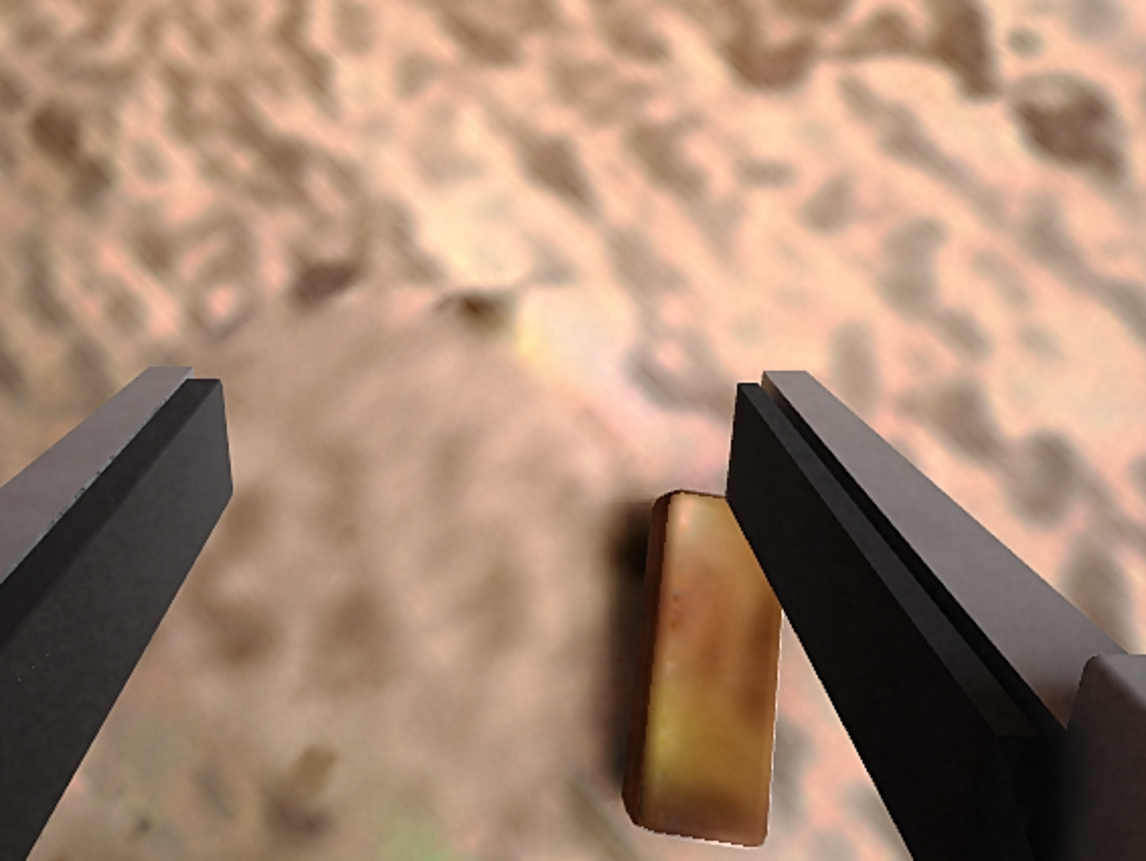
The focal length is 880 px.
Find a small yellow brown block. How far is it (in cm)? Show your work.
Position in the image: (701, 762)
Edge pixels: (636, 661), (779, 675)
Apparent span = sqrt((779 - 636)**2 + (675 - 661)**2) = 144 px
True span ~ 2.3 cm
Depth = focal length * true span / apparent span = 880 * 2.3 / 144 = 14.1 cm
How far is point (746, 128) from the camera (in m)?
0.18
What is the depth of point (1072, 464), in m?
0.16
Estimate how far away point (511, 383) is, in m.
0.17
